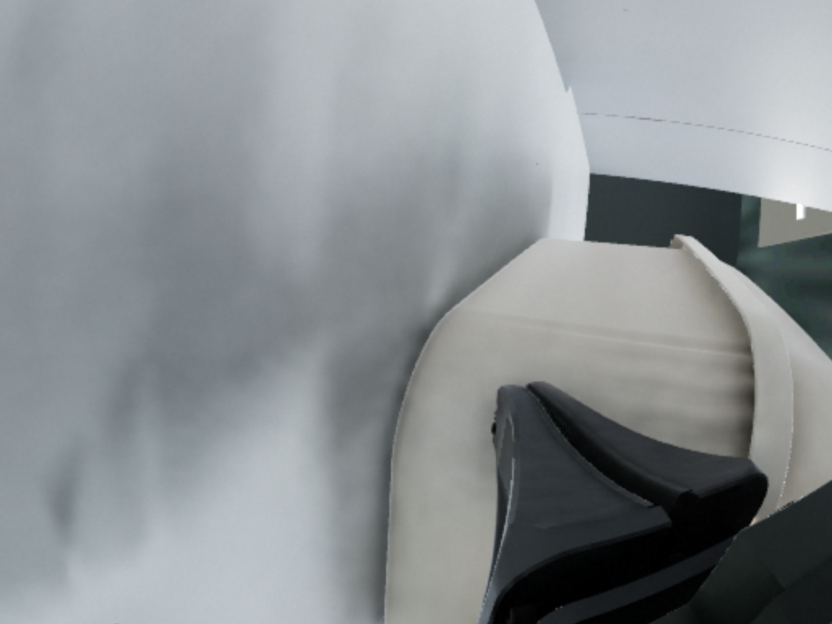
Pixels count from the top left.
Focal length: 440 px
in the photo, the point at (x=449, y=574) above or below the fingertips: below
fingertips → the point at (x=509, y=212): 18 centimetres
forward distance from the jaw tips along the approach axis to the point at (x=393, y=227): 4 centimetres
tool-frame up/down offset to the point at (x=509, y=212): up by 3 centimetres
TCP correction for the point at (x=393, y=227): left by 4 centimetres, up by 5 centimetres
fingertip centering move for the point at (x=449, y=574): left by 1 centimetre, down by 9 centimetres
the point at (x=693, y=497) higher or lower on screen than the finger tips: lower
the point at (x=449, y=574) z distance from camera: 15 centimetres
